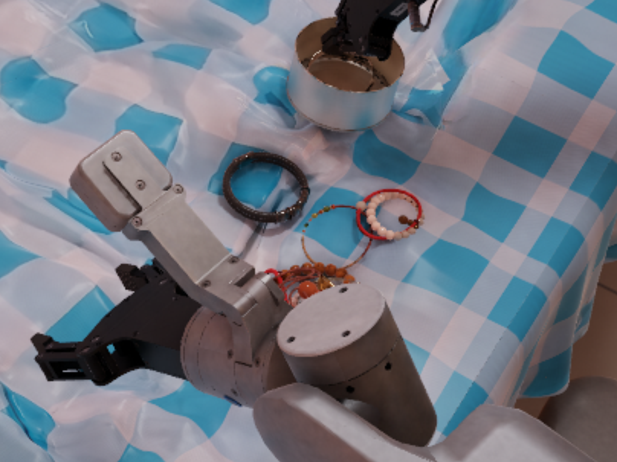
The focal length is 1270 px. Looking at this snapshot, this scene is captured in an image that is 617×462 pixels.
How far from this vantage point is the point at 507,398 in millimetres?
1060

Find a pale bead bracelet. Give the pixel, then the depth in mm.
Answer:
(377, 200), 1092 mm

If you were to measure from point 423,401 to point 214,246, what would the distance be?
0.141m

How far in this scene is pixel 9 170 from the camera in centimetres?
110.6

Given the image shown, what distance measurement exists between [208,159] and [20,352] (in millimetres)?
263

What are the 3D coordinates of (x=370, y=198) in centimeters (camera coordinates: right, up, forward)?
(5.3, 2.8, 109.7)

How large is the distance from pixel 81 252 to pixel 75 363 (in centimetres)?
26.3

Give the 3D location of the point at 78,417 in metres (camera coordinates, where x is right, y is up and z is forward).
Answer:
(-0.173, -0.140, 0.952)

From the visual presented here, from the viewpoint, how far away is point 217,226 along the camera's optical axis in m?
1.083

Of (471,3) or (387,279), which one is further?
(471,3)

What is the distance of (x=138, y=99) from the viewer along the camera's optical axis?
1169 millimetres

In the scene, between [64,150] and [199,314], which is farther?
[64,150]

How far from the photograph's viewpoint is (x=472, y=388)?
0.998 meters

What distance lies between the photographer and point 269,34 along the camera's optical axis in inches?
47.21

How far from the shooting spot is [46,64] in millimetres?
1190

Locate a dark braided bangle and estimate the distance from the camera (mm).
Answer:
(254,217), 1083 mm

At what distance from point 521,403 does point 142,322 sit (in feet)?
3.044

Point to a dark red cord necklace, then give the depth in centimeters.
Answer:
(304, 293), 103.1 centimeters

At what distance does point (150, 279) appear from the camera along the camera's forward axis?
834 millimetres
